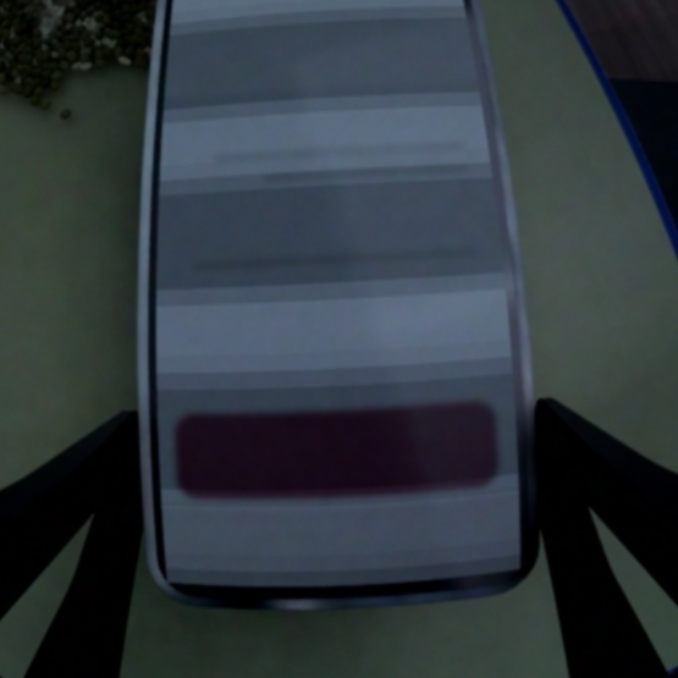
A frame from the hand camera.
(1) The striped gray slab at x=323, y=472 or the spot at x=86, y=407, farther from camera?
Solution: spot at x=86, y=407
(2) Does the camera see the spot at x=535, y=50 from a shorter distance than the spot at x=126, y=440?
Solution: no
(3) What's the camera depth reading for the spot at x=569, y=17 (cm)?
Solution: 20.3
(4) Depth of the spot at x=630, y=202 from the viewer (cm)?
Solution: 19.6
